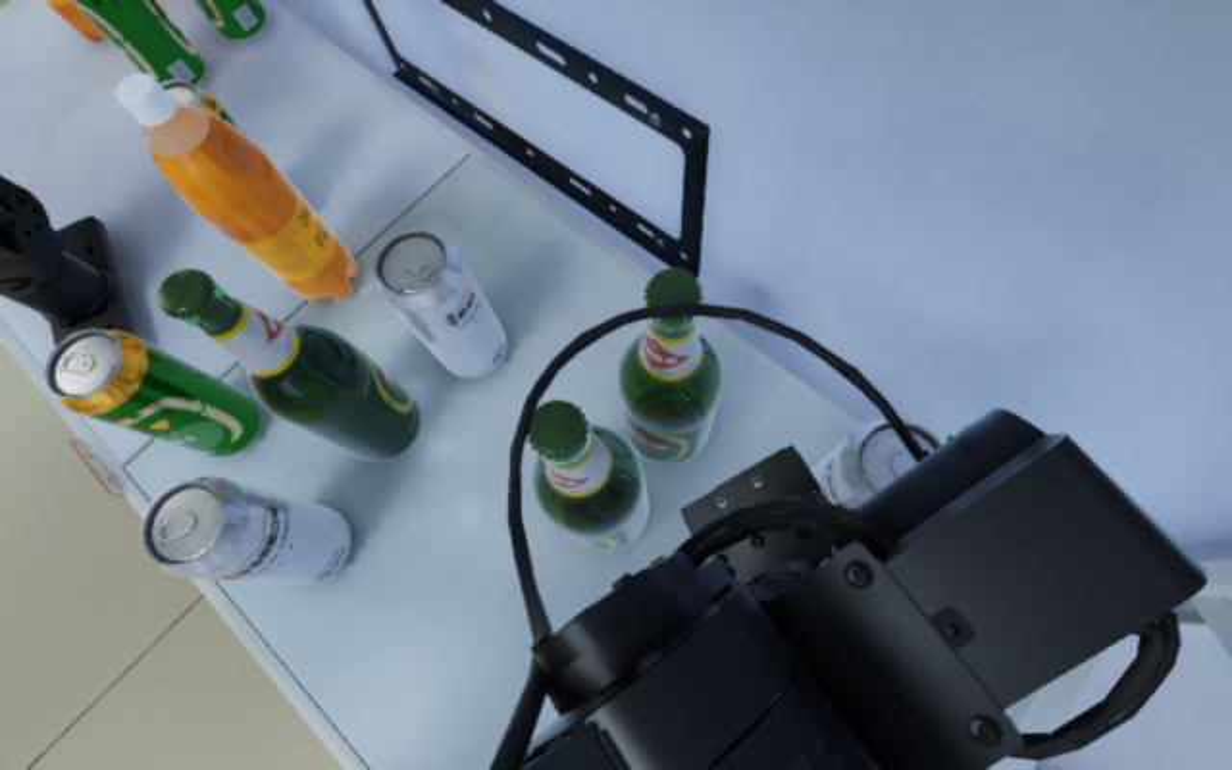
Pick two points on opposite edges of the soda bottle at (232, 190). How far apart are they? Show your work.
Actual size ≈ 7.0 cm
Endpoints: (204, 219), (267, 156)
Size in the image = √((267 − 204)² + (219 − 156)²) = 89 px
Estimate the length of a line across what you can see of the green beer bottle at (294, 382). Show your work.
Actual size ≈ 7.1 cm
Endpoints: (274, 413), (330, 329)
Size in the image = √((330 − 274)² + (413 − 329)²) = 101 px
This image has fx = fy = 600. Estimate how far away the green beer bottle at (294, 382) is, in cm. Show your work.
Distance = focal length × actual size / size in the image = 600 × 7.1 / 101 = 42.2 cm
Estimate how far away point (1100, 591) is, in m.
0.12
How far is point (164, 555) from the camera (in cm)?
38.5
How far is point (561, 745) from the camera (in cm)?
9.3
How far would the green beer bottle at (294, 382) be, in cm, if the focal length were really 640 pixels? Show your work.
Distance = focal length × actual size / size in the image = 640 × 7.1 / 101 = 45.0 cm
